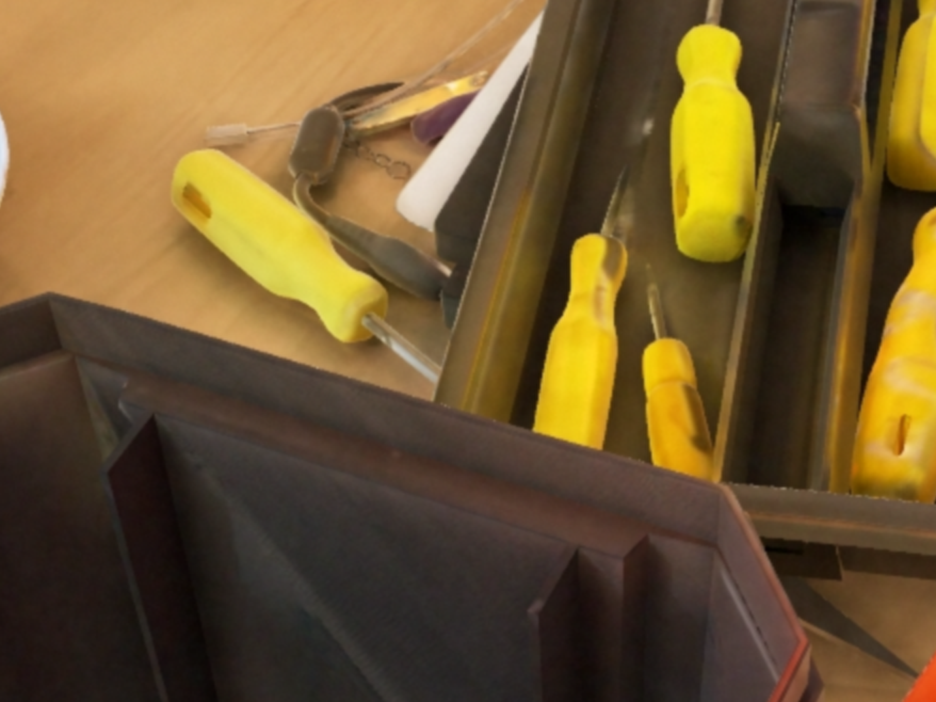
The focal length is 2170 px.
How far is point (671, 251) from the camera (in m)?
0.609
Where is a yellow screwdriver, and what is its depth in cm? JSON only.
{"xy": [729, 175], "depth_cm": 60.3}
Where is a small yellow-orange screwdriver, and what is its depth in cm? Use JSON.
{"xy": [671, 414], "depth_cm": 55.4}
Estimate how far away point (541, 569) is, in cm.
43.1
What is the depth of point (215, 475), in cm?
45.9
